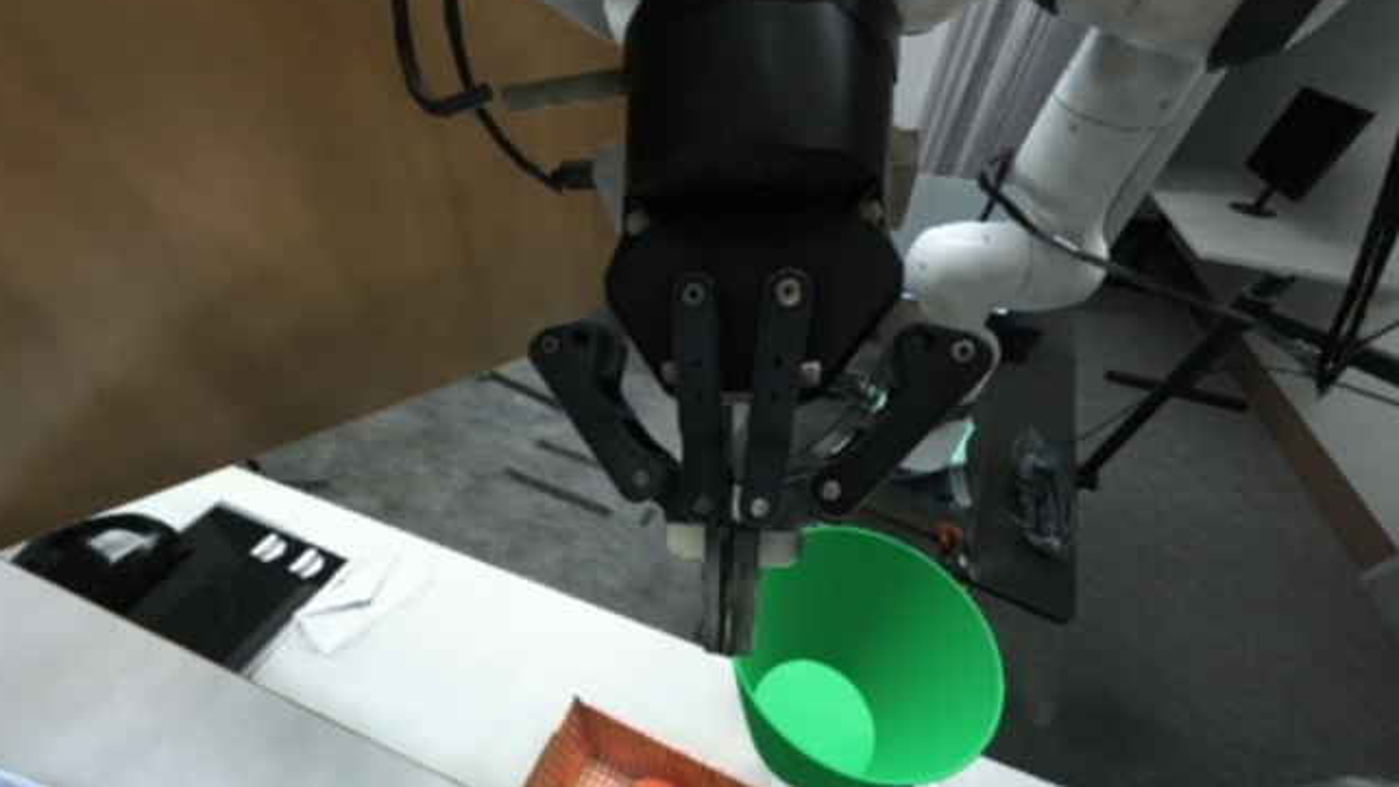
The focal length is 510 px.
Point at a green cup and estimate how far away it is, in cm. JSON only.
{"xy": [879, 648], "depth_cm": 20.1}
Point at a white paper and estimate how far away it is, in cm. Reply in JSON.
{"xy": [360, 602], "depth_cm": 76.7}
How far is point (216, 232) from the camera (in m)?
0.240
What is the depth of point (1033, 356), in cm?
125.3
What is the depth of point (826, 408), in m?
1.072
